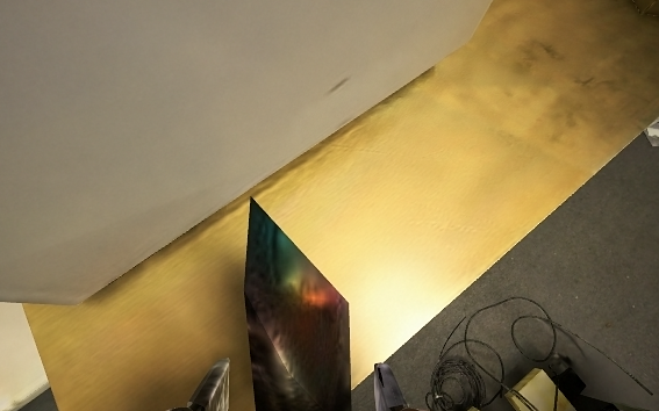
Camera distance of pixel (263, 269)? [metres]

Depth: 0.110 m.

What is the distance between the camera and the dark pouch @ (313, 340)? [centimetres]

Depth: 13.0 cm.

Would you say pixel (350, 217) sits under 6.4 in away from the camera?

no

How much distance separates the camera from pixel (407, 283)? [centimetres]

It's roughly 24.8 cm from the lens.

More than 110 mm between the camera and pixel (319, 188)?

yes

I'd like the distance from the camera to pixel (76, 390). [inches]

Close to 8.2 in.

